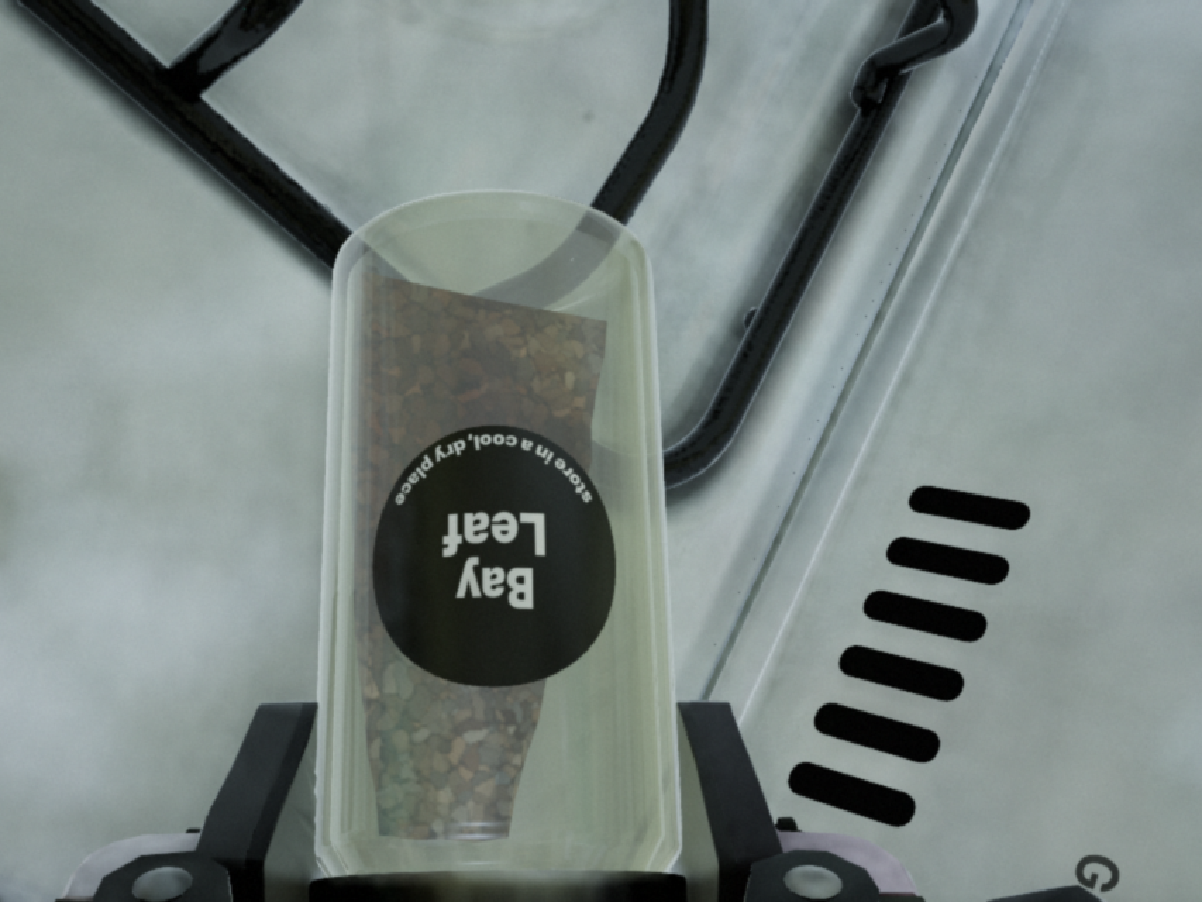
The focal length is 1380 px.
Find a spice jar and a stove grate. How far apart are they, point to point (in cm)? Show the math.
Spice jar: pixel (430, 568), depth ≈ 14.9 cm
Stove grate: pixel (206, 54), depth ≈ 19.1 cm
Gap across the image ≈ 7.5 cm
Depth gap = 19.1 - 14.9 = 4.2 cm
Distance = √(gap across the image² + depth gap²) = √(7.5² + 4.2²) = 8.6 cm
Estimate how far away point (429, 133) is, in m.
0.25
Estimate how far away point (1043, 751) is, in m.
0.21
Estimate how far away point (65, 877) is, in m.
0.18
